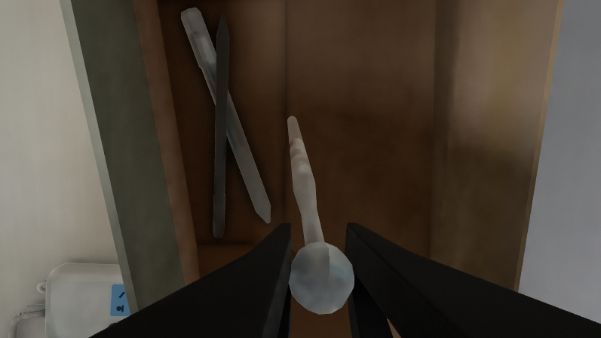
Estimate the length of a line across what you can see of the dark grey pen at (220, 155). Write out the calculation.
Real size ≈ 19.8 cm
Opposite edges: (219, 237), (223, 14)
Apparent size = √((223 − 219)² + (237 − 14)²) = 223 px
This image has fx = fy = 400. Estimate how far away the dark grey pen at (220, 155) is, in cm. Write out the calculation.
Distance from the camera = focal length × real size ÷ apparent size = 400 × 19.8 ÷ 223 = 35.5 cm
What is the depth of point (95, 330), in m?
0.370
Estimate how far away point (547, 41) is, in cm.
11.0
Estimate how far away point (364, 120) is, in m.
0.227
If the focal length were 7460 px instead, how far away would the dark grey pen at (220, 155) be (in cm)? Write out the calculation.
Distance from the camera = focal length × real size ÷ apparent size = 7460 × 19.8 ÷ 223 = 662.4 cm
